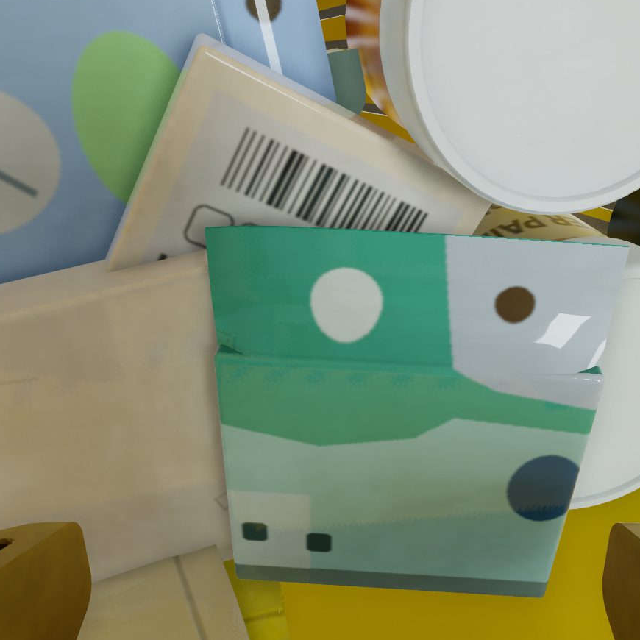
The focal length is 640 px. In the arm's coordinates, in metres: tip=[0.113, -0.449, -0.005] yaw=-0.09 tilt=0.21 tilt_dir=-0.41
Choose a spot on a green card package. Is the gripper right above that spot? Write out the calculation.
Green card package: pixel (463, 421)
Going straight down, the gripper lands at: (321, 457)
Error right in the picture ≈ 0.023 m
Error up in the picture ≈ 0.009 m
Picture right, in the arm's axes = (cos(yaw), sin(yaw)) = (cos(-0.09), sin(-0.09)) = (0.996, -0.090)
Picture up, in the arm's axes = (-sin(yaw), cos(yaw)) = (0.090, 0.996)
Move = error right · picture right + error up · picture up = 0.023 · (0.996, -0.090) + 0.009 · (0.090, 0.996) = (0.024, 0.007) m
Target = tip + move = (0.113, -0.449) + (0.024, 0.007) = (0.137, -0.442) m
Length of the move = √(0.024² + 0.007²) = 0.025 m
Lined up (within 0.02 m)? 0.025 ≥ 0.02, so no
